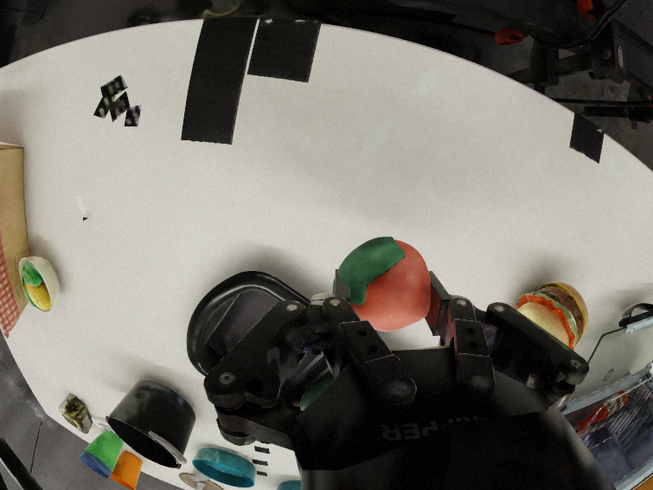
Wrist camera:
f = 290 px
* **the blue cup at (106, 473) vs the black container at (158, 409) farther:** The blue cup.
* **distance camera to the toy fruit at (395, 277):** 0.13 m.
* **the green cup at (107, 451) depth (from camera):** 0.37 m.
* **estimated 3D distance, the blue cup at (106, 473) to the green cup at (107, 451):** 0.05 m.
